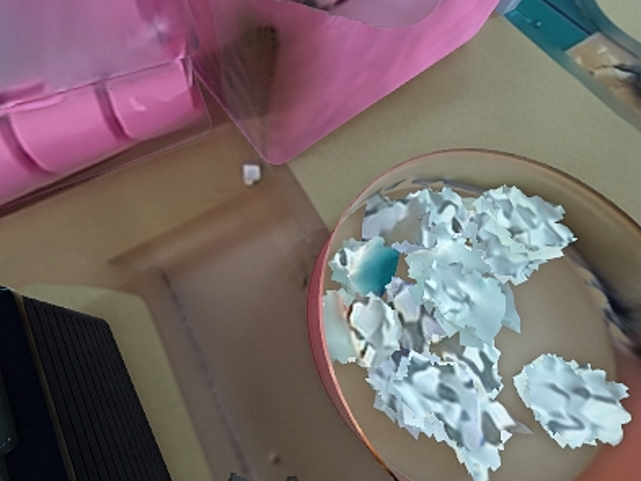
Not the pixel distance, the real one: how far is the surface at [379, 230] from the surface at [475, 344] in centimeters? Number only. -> 12.0
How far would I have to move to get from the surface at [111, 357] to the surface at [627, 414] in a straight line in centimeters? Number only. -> 42.3
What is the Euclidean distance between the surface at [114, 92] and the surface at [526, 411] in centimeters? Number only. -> 44.8
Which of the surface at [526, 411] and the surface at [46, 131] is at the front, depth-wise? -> surface at [46, 131]
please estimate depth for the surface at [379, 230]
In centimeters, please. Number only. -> 33.9
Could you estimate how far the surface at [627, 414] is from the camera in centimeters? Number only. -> 33.1
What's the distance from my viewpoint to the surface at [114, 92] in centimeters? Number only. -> 23.6
